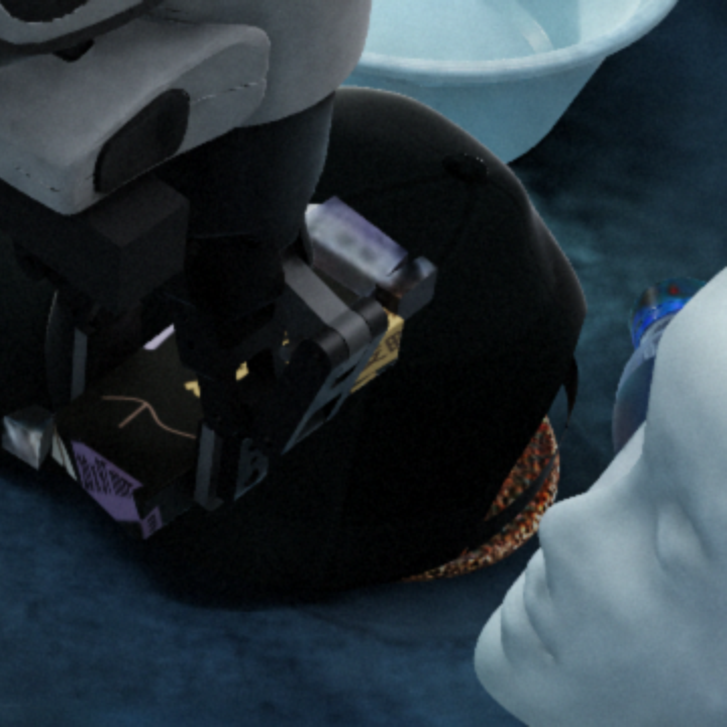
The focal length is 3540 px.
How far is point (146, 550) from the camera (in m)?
1.266
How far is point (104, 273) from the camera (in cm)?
89.9
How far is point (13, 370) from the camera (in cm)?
130.2
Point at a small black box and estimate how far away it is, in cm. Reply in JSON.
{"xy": [152, 414], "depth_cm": 106.0}
